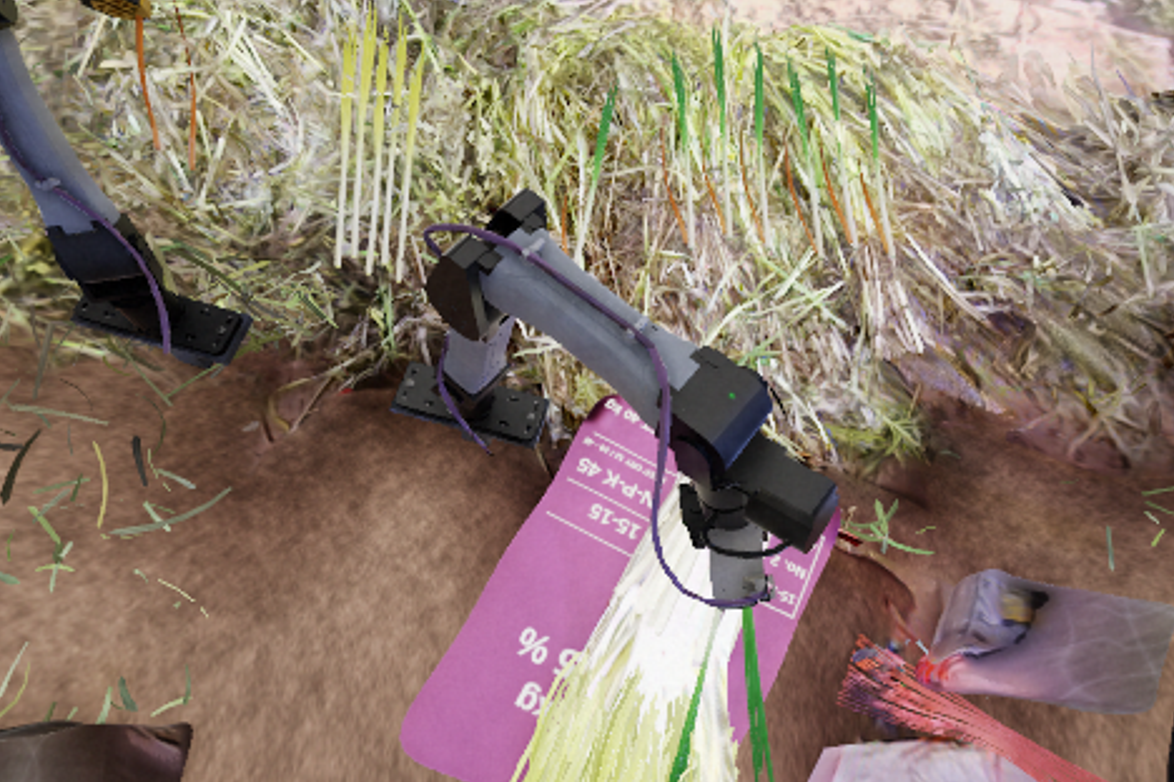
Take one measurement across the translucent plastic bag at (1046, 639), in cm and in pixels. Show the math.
True span ~ 17.7 cm
Endpoints: (1034, 701), (1057, 586)
Span in pixels = sqrt((1057 - 1034)**2 + (701 - 586)**2) = 117 px
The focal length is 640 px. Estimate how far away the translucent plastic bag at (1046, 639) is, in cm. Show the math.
Depth = focal length * true span / span in pixels = 640 * 17.7 / 117 = 96.8 cm
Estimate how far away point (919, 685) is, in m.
0.982
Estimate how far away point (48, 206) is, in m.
0.730
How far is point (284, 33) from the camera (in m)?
1.033
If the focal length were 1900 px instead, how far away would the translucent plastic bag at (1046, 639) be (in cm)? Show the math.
Depth = focal length * true span / span in pixels = 1900 * 17.7 / 117 = 287.4 cm
